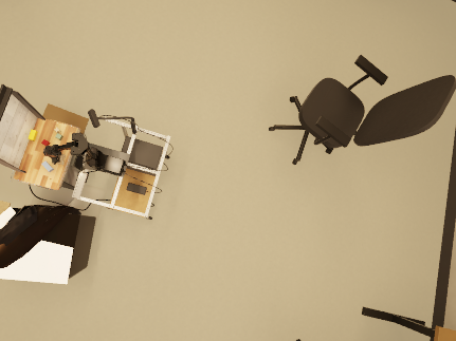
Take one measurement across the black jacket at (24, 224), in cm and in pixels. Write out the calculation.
Real span ≈ 21.6 cm
Opposite edges: (15, 212), (38, 242)
Span in the image = √((38 − 15)² + (242 − 212)²) = 38 px
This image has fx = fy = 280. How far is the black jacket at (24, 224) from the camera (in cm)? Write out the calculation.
Distance = focal length × real span ÷ span in the image = 280 × 21.6 ÷ 38 = 159.2 cm
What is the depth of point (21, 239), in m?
1.595
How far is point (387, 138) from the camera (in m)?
1.732
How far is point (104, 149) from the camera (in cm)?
169.3
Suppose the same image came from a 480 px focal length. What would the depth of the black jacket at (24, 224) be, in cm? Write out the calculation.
Distance = focal length × real span ÷ span in the image = 480 × 21.6 ÷ 38 = 272.8 cm
